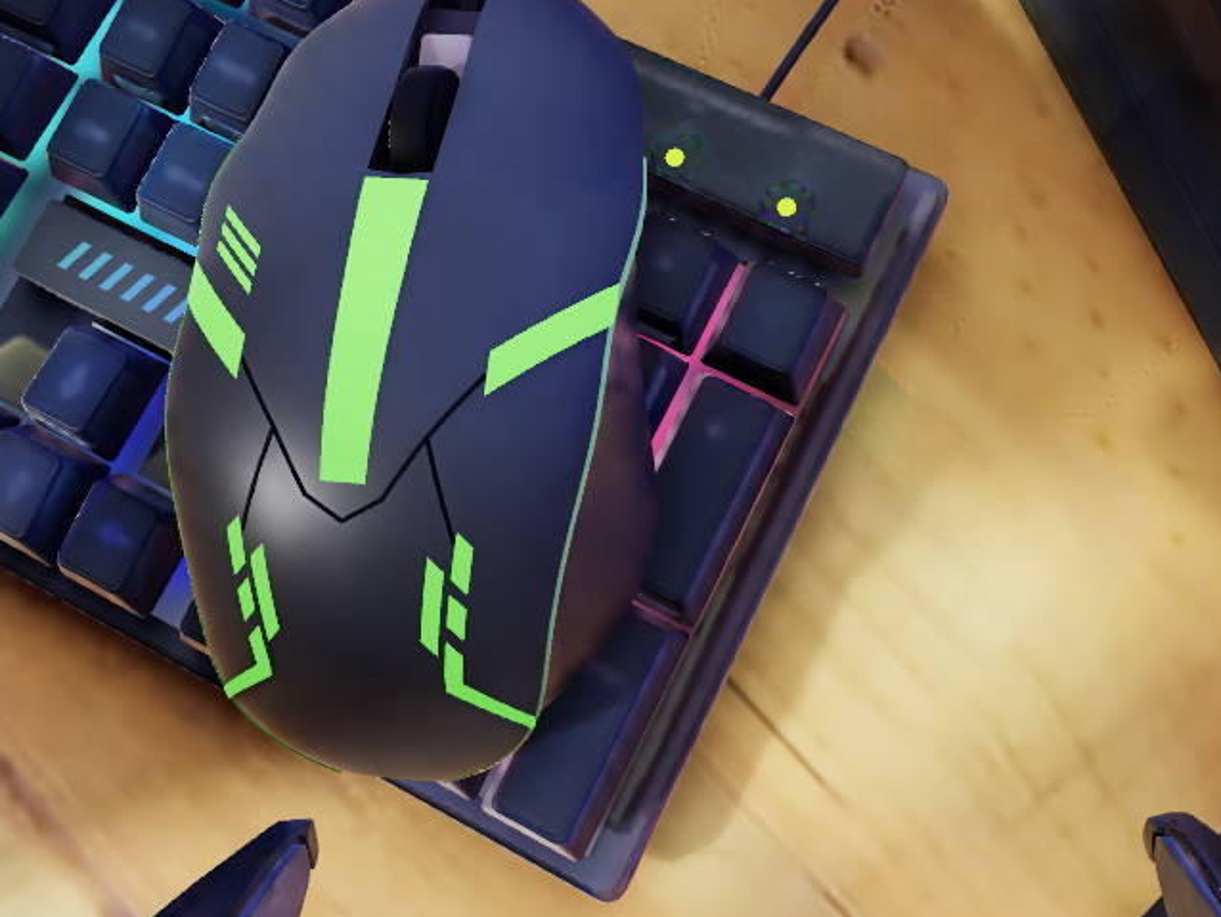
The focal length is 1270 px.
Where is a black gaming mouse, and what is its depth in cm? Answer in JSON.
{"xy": [479, 257], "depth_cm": 16.6}
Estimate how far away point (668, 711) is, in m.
0.201
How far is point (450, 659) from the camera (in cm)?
16.4
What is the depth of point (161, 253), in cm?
21.7
